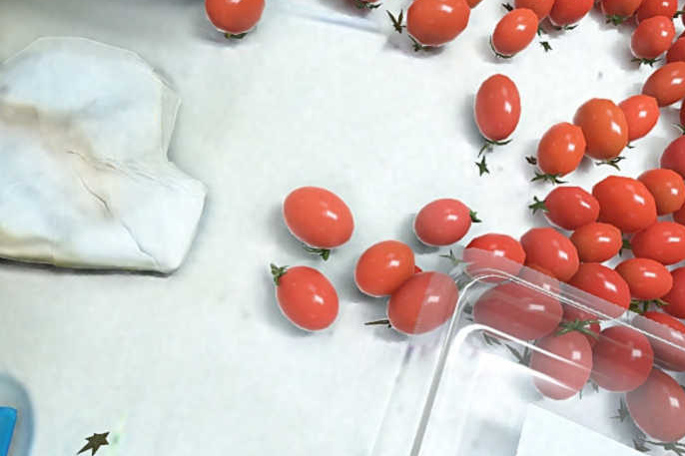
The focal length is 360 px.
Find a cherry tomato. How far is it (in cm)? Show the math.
Location: (398, 265)
Opposite edges: (360, 289), (407, 245)
Size in the image = √((407 − 360)² + (289 − 245)²) = 64 px
True size ≈ 2.8 cm
Depth = focal length × true size / size in the image = 360 × 2.8 / 64 = 15.7 cm
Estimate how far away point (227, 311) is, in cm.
15.6
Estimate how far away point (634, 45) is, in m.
0.234
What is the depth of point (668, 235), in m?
0.179
